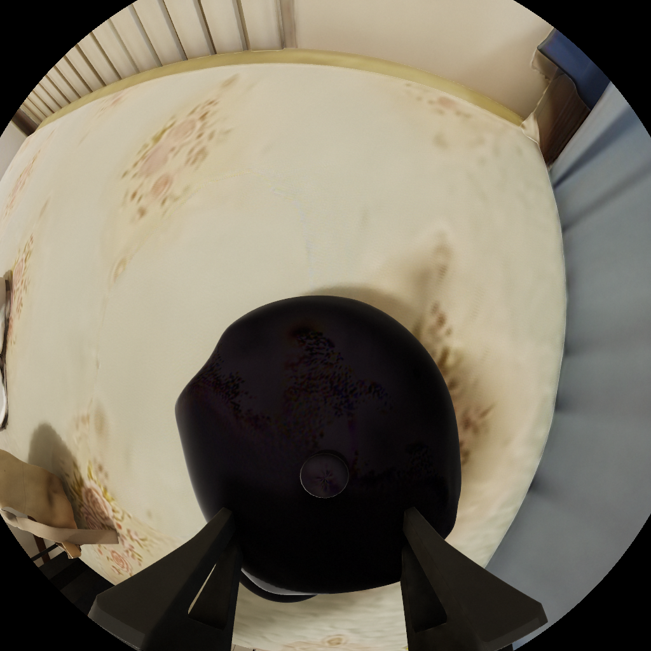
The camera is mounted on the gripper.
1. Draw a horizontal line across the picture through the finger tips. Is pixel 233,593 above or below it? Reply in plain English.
Pixel 233,593 appears below the finger tips in the picture.
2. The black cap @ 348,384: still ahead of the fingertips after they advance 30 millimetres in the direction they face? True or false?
False.
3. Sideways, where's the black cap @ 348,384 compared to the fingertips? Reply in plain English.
That's 10 millimetres to the right.
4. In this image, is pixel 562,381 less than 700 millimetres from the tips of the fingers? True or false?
True.
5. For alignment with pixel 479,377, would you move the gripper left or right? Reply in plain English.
The answer is right.
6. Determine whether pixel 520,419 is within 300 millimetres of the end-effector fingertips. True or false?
True.
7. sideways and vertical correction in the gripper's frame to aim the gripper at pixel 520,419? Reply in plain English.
Shift 189 millimetres to the right and 42 millimetres down.
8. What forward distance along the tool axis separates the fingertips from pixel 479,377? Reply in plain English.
105 millimetres along the approach axis.
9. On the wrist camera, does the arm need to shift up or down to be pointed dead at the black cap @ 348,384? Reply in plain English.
Go up.
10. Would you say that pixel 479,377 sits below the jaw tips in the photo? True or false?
False.
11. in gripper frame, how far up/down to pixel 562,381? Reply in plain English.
In the end effector's frame, the vertical correction needed to align with pixel 562,381 is 15 millimetres down.
